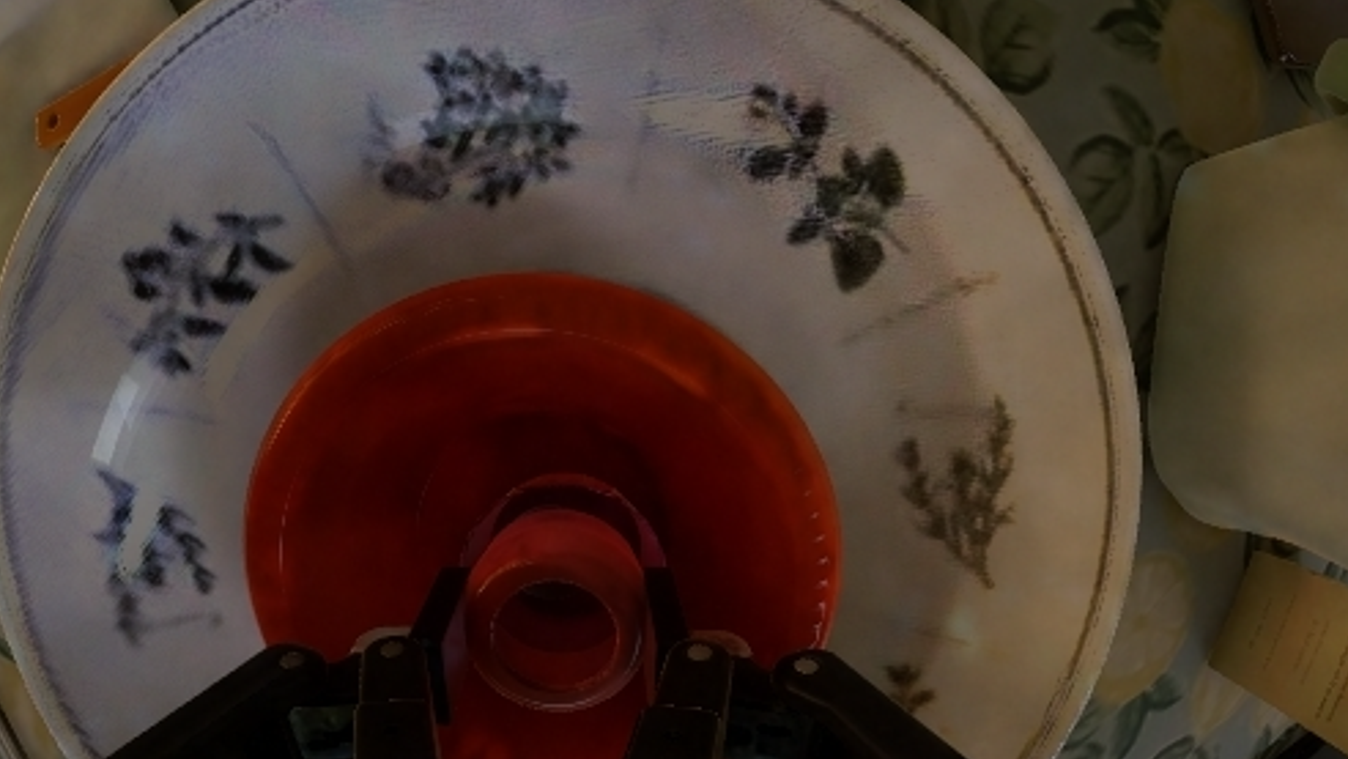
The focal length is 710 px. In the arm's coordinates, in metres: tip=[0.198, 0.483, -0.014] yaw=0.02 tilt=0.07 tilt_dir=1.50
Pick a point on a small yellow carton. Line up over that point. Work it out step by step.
Small yellow carton: pixel (1280, 612)
Going straight down, the gripper lands at: (562, 556)
Offset right in the image ≈ 0.321 m
Offset up in the image ≈ -0.051 m
Image right, in the arm's axes = (cos(yaw), sin(yaw)) = (cos(0.02), sin(0.02)) = (1.000, 0.020)
Image up, in the arm's axes = (-sin(yaw), cos(yaw)) = (-0.020, 1.000)
Move = offset right × image right + offset up × image up = 0.321 × (1.000, 0.020) + (-0.051) × (-0.020, 1.000) = (0.322, -0.045) m
Goal = tip + move = (0.198, 0.483) + (0.322, -0.045) = (0.520, 0.438) m
Length of the move = √(0.322² + (-0.045)²) = 0.325 m
Lined up already (within 0.02 m)? 0.325 ≥ 0.02, so no
